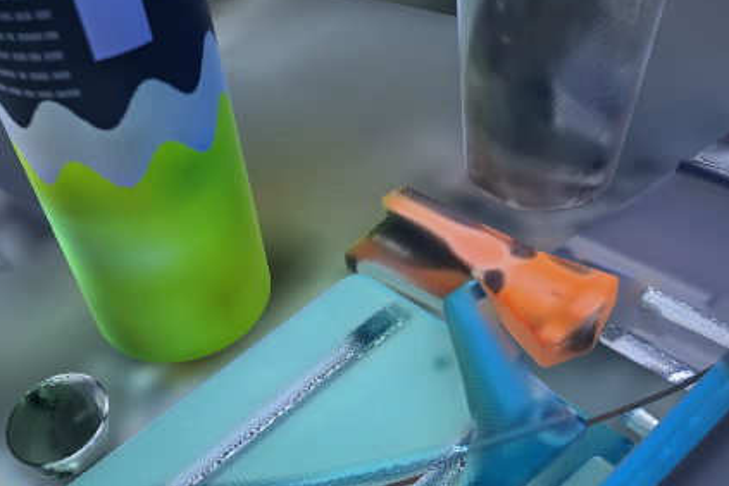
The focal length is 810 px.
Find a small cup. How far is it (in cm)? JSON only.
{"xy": [40, 423], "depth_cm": 24.9}
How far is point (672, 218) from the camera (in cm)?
27.9
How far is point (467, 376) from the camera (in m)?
0.218
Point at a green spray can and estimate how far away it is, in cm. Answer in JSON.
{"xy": [149, 102], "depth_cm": 19.7}
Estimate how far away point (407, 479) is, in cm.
21.4
